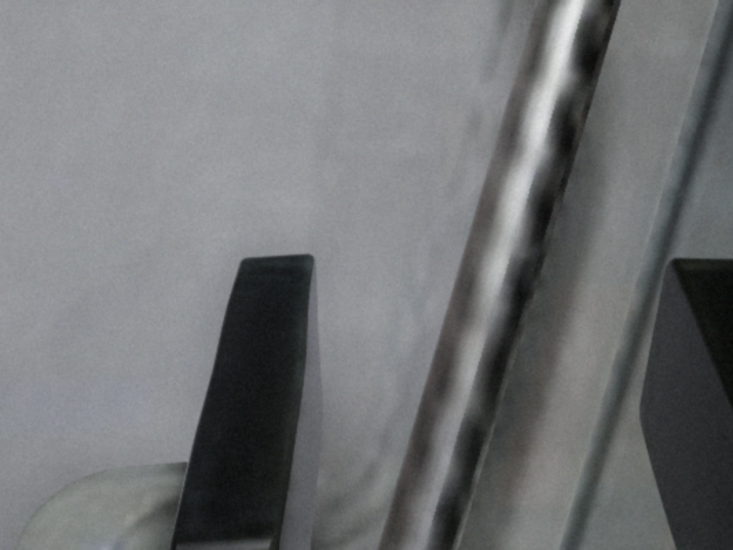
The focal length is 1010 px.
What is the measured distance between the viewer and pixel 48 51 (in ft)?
0.312

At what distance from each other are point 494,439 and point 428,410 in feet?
0.200

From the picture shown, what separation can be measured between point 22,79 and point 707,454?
0.229 ft

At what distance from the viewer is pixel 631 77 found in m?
0.161

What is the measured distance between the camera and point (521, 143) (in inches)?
3.91

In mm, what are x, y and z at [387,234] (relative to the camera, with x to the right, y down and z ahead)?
(3, -5, 133)

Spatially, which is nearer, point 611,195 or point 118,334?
point 118,334

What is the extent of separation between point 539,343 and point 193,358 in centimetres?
6.8

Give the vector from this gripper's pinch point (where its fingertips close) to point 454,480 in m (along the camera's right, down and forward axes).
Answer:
(-0.003, 0.016, 0.001)

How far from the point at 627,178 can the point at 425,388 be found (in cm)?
7.9

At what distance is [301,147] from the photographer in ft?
0.390

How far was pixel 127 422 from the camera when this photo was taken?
0.112 m

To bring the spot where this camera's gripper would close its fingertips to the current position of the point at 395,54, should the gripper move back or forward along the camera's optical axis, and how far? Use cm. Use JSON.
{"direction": "forward", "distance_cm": 2.3}

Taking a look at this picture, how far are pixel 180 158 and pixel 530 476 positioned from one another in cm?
9.3

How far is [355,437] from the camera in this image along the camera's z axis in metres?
0.139

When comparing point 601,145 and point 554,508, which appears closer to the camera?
point 601,145

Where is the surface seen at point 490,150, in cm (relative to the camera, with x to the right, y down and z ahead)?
(1.8, -1.8, 14.2)

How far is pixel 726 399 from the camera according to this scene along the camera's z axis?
7.9 cm

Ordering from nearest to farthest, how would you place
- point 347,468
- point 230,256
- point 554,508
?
point 230,256 → point 347,468 → point 554,508

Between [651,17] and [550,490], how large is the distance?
8.3 cm

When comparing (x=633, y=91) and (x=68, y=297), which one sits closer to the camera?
(x=68, y=297)

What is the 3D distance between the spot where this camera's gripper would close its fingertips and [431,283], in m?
0.039

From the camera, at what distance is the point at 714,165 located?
198mm

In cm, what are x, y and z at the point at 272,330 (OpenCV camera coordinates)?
(-0.8, 0.5, 8.5)

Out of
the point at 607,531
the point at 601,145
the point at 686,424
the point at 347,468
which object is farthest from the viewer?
the point at 607,531

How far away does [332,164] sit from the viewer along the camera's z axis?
0.123m

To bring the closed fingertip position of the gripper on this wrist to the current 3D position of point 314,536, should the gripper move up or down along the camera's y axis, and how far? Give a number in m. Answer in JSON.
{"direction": "down", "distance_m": 0.031}
